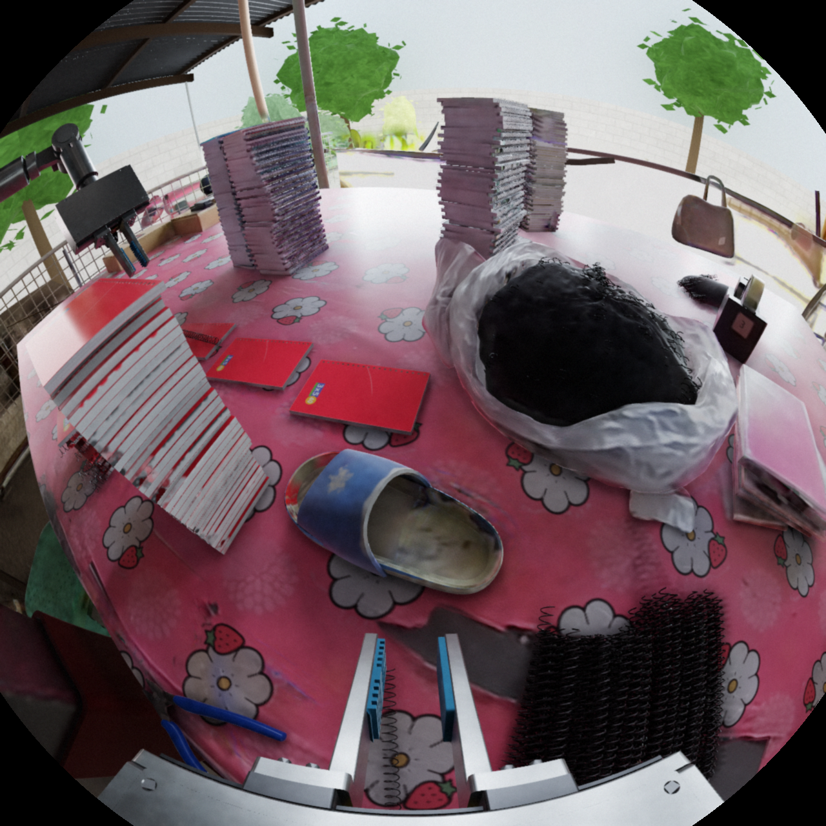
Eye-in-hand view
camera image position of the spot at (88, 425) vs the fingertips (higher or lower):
higher
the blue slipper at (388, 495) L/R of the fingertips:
left
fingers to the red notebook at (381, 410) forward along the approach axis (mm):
196
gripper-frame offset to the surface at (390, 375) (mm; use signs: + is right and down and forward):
[-23, -150, 227]
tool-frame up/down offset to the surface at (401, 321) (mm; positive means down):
-230
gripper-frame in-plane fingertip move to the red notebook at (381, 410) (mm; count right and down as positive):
[-30, -113]
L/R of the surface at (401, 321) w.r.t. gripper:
left
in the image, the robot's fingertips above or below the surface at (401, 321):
below
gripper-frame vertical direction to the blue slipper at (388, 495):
up
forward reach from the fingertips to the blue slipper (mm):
130
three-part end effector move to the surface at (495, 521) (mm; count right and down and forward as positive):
[65, -27, 122]
